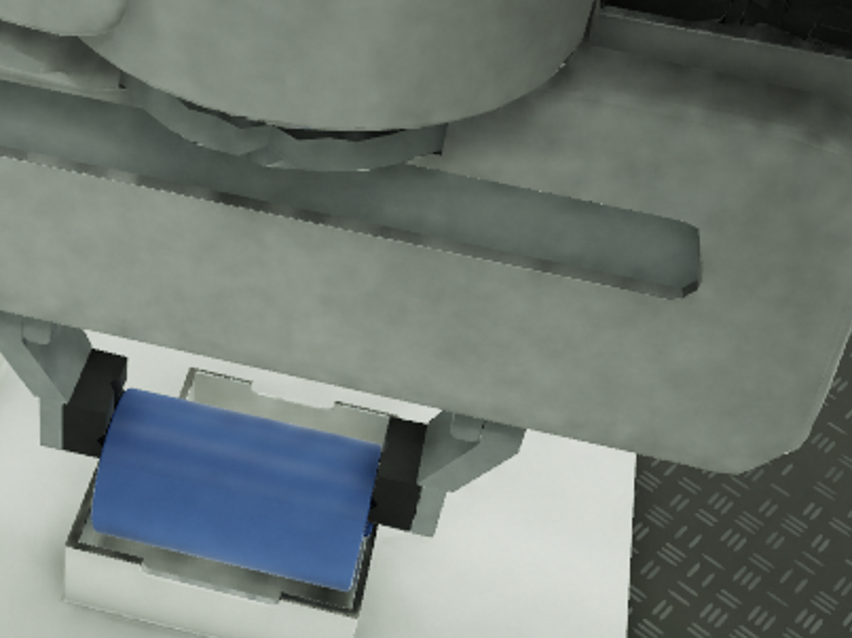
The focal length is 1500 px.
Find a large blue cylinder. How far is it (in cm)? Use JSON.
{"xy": [174, 472], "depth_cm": 31.5}
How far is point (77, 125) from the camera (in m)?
0.253
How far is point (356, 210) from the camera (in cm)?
25.2
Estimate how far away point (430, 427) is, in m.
0.313
